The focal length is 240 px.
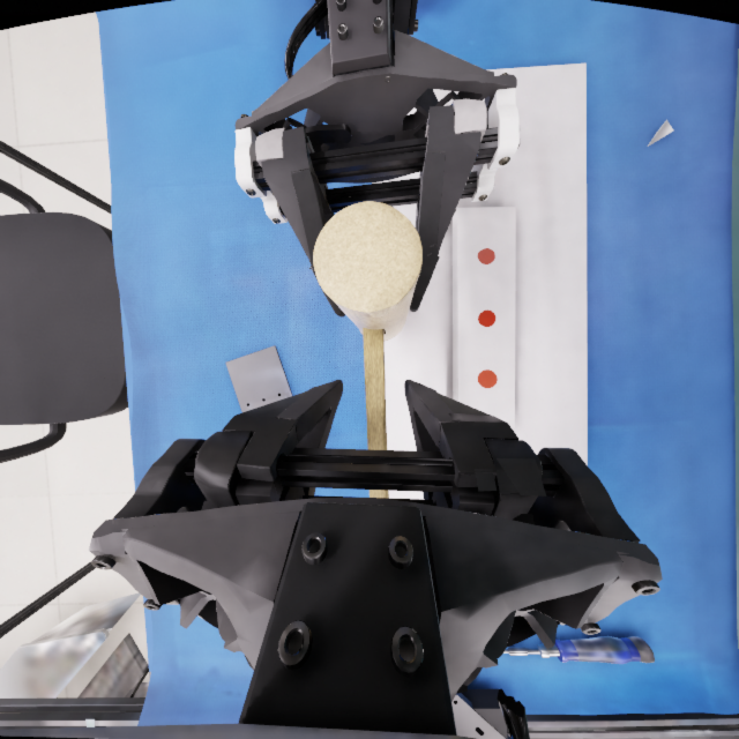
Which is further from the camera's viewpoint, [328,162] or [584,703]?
[584,703]

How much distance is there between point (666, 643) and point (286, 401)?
1.674 feet

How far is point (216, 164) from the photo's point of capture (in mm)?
276

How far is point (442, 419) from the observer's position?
0.301 ft

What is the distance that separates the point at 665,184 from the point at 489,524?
430 millimetres

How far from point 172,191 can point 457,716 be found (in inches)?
25.69

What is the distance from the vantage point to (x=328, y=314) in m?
0.278

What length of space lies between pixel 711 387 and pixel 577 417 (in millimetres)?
160

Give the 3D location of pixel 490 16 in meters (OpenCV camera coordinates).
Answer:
(0.131, -0.382, 0.263)

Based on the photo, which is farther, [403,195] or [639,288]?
[639,288]

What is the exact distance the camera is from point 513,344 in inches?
9.50

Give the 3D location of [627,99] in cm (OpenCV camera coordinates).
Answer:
(27.8, -29.1, 26.2)

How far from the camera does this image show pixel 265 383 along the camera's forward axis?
280 millimetres

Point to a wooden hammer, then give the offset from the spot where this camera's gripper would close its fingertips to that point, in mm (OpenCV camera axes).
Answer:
(386, 259), offset (4, -50, -72)

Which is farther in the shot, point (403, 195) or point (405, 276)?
point (403, 195)

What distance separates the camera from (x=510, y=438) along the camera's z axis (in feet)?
0.271

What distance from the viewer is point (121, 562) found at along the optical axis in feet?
0.222

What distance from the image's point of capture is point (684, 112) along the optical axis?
0.260m

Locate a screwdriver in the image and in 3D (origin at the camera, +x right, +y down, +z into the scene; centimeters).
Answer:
[596,650], at (24.8, 30.8, 26.5)
